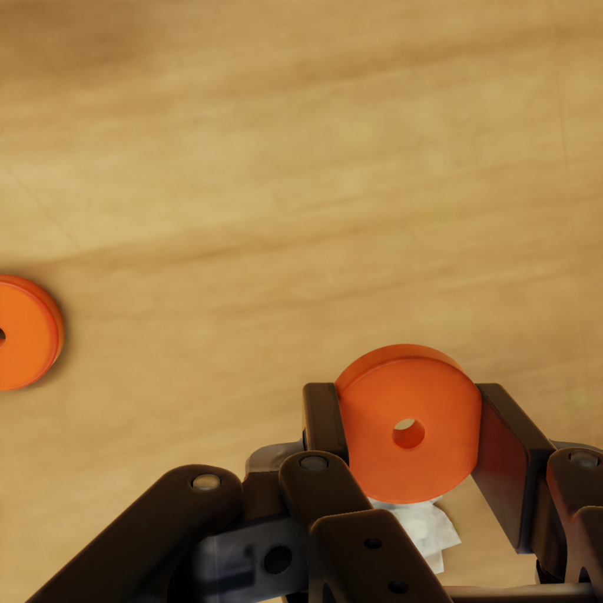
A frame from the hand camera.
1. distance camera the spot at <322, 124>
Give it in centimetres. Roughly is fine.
From where the picture was taken, the spot at <322, 124> is about 23 cm away.
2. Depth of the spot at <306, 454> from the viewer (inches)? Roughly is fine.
Relative to the camera, the spot at <306, 454> sits at a depth of 5 in.
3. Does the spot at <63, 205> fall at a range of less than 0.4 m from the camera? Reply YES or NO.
YES
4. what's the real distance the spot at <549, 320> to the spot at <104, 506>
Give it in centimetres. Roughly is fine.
The distance of the spot at <549, 320> from the spot at <104, 506> is about 17 cm.
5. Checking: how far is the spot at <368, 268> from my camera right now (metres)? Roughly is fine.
In camera coordinates, the spot at <368, 268> has a depth of 0.24 m.
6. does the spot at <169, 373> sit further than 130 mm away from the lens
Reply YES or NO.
YES
